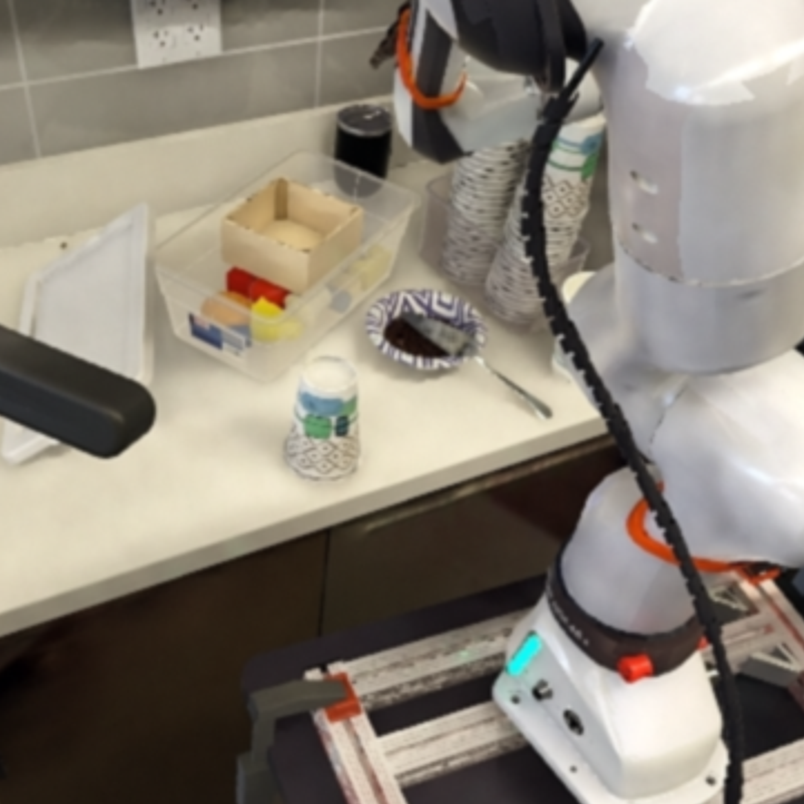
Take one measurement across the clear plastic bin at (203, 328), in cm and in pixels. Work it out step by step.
True span ≈ 21.0 cm
Edge pixels: (232, 191), (342, 316)
Apparent span = √((342 - 232)² + (316 - 191)²) = 167 px
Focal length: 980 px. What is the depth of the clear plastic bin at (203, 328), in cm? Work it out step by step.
Depth = focal length · true span / apparent span = 980 · 21.0 / 167 = 123.2 cm
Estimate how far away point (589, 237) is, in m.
1.244
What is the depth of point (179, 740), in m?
1.369
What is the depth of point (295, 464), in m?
1.088
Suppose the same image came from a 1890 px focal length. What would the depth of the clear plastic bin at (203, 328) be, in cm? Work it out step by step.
Depth = focal length · true span / apparent span = 1890 · 21.0 / 167 = 237.7 cm
